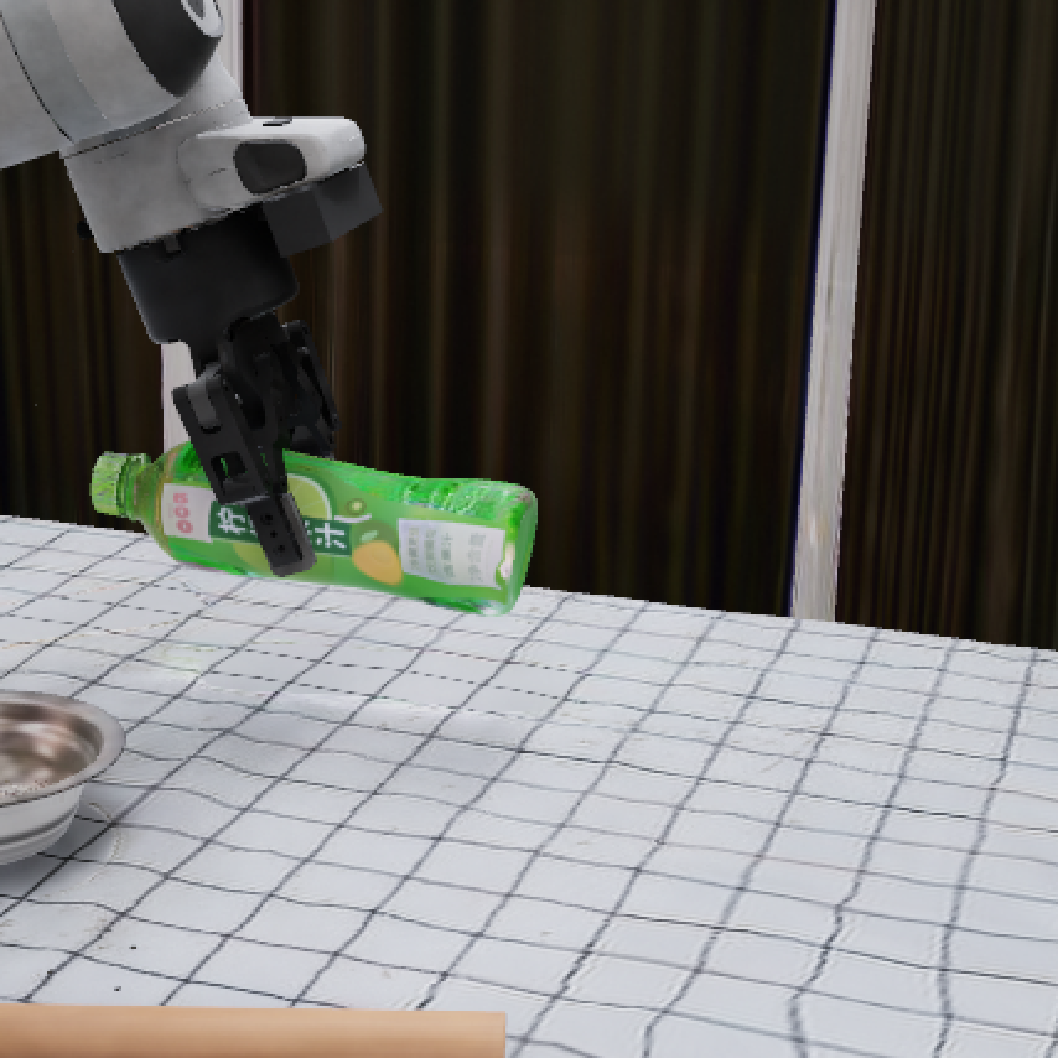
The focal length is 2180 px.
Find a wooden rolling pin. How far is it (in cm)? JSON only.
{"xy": [204, 1044], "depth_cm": 78.5}
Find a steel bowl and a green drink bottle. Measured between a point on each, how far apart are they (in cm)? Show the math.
Steel bowl: at (68, 729), depth ≈ 100.7 cm
Green drink bottle: at (479, 531), depth ≈ 103.8 cm
Offset across the image ≈ 20.8 cm
Depth offset = 103.8 − 100.7 = 3.1 cm
Total distance = √(offset across the image² + depth offset²) = √(20.8² + 3.1²) = 21.0 cm
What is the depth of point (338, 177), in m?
1.017
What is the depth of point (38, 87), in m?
0.889
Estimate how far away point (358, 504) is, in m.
1.047
